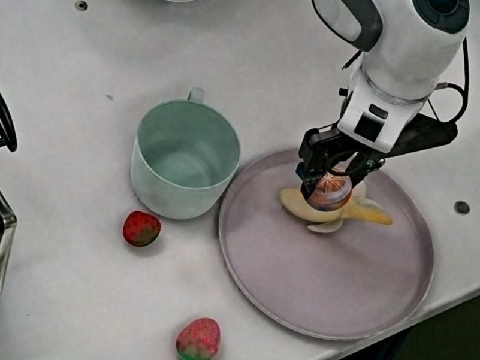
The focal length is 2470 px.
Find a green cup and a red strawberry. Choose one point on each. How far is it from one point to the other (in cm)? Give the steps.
Green cup: at (206, 142), depth ≈ 298.2 cm
Red strawberry: at (141, 226), depth ≈ 288.1 cm
Offset across the image ≈ 12.3 cm
Depth offset = 298.2 - 288.1 = 10.1 cm
Distance = √(offset across the image² + depth offset²) = √(12.3² + 10.1²) = 15.9 cm
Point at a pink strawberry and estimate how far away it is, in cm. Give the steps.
Pixel: (197, 344)
Opposite edges: (176, 338), (220, 338)
Apparent size = 220 - 176 = 44 px
True size ≈ 5.0 cm
Distance = focal length × true size / apparent size = 2470 × 5.0 / 44 = 280.7 cm
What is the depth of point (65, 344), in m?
2.81
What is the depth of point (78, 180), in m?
2.94
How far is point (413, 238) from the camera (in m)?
3.01
